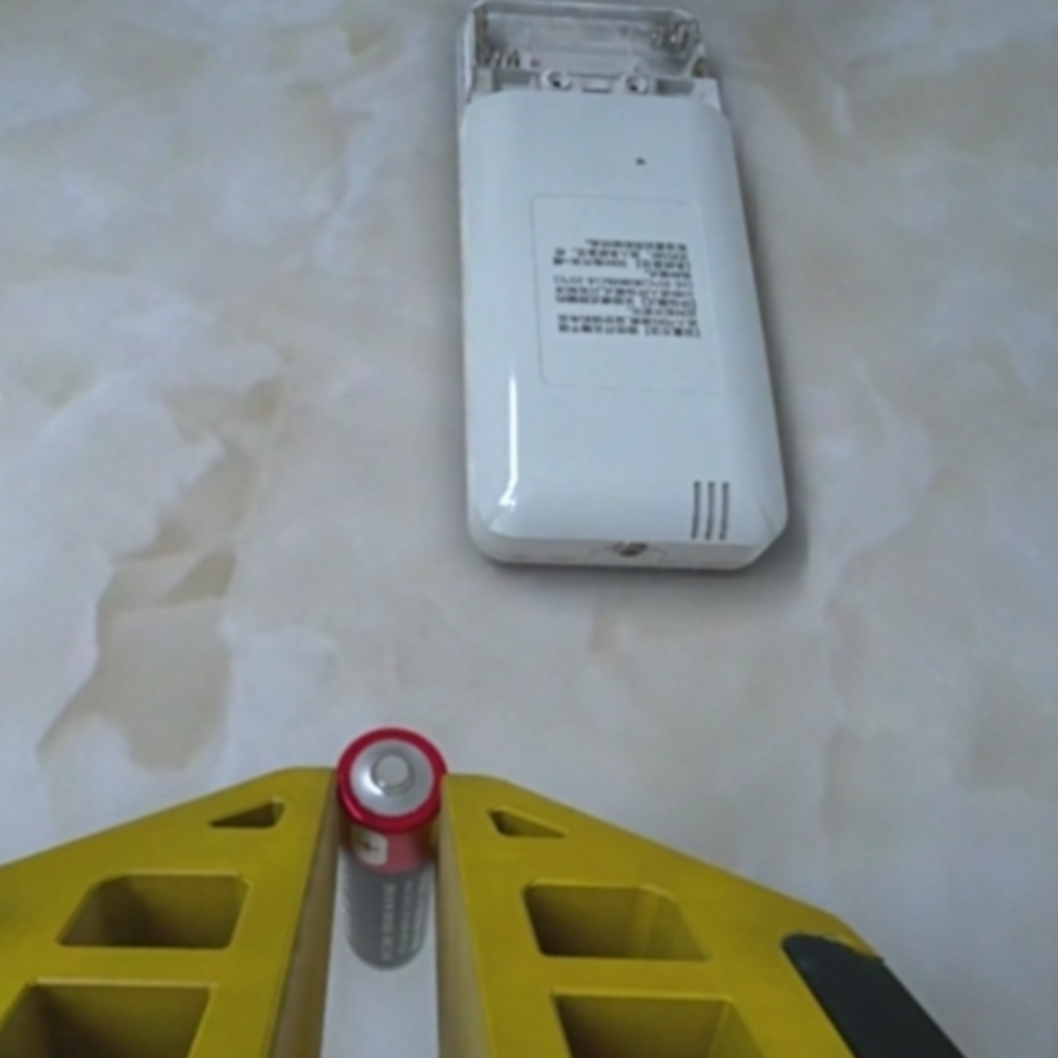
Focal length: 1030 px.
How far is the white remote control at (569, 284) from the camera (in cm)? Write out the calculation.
True size ≈ 5.4 cm
Endpoints: (462, 287), (753, 280)
Size in the image = √((753 − 462)² + (287 − 280)²) = 291 px
Depth = focal length × true size / size in the image = 1030 × 5.4 / 291 = 19.1 cm
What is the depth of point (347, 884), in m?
0.10
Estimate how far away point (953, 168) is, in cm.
22.7
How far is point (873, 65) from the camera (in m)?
0.24
